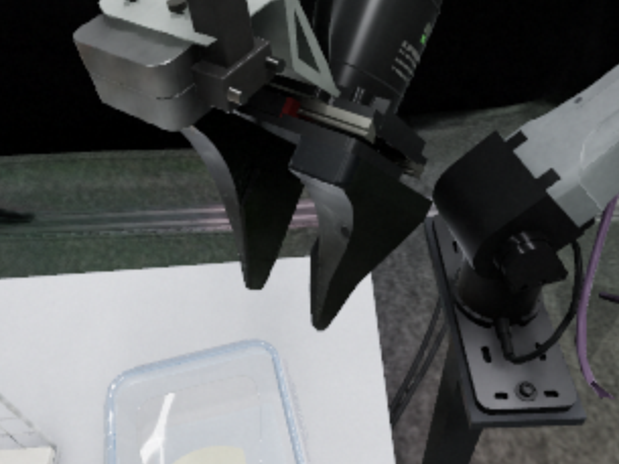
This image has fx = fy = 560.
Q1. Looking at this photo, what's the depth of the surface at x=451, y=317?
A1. Depth: 48 centimetres.

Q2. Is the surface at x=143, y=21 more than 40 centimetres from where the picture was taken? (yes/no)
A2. no

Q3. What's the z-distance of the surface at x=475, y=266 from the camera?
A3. Estimated at 38 centimetres.

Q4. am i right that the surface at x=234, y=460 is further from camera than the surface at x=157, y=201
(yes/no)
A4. no

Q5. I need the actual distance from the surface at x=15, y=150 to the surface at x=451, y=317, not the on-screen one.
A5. About 137 centimetres.

